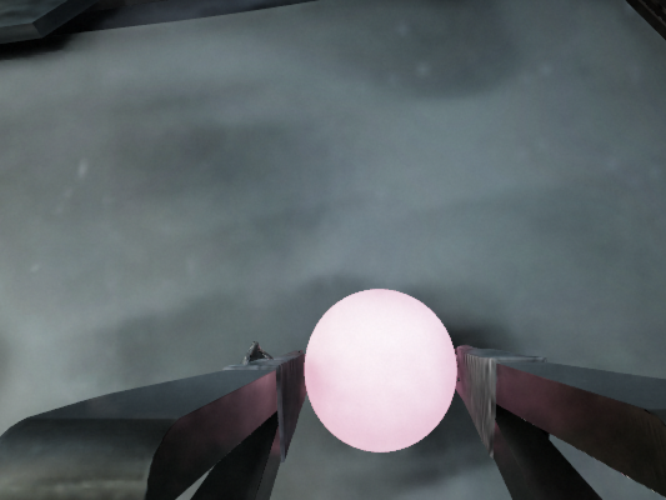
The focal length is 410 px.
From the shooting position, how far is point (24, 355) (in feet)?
0.564

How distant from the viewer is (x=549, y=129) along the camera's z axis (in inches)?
8.75

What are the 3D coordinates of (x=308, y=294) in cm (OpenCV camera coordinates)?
(-1.1, 1.9, 18.0)

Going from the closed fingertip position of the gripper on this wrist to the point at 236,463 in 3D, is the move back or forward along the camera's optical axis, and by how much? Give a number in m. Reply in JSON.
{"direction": "back", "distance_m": 0.034}

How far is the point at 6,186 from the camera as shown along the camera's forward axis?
0.214 metres

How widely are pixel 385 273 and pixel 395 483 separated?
83 millimetres

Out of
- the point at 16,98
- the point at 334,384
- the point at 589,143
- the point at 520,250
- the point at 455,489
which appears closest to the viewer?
the point at 334,384

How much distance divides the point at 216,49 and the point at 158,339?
0.186 m

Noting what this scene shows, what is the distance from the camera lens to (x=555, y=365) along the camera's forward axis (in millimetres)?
84

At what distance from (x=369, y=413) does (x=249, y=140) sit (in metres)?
0.171

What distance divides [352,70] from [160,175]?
0.129 meters

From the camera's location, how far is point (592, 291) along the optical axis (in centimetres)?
17.5

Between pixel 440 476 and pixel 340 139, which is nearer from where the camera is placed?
pixel 440 476

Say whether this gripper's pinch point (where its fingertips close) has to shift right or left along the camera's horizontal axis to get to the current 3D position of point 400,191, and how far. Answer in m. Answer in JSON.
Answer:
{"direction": "right", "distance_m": 0.021}

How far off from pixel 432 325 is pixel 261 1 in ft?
0.915

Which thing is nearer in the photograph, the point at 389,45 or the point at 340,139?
the point at 340,139

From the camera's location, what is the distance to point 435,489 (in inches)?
5.60

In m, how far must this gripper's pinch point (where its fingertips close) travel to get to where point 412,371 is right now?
0.029

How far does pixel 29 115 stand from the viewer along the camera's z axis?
0.782 ft

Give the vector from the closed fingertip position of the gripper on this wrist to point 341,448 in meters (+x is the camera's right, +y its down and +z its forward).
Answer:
(-0.010, 0.042, 0.029)

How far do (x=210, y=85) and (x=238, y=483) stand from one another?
0.737 feet

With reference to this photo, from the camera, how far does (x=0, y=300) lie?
184 millimetres

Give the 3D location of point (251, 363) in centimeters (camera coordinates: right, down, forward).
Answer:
(-1.9, 2.7, 9.8)

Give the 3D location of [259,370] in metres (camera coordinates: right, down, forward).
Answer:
(-0.016, 0.027, 0.092)

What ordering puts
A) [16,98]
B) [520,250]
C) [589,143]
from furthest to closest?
[16,98], [589,143], [520,250]

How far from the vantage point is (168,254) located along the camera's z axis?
0.630 ft

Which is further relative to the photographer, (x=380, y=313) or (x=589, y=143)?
(x=589, y=143)
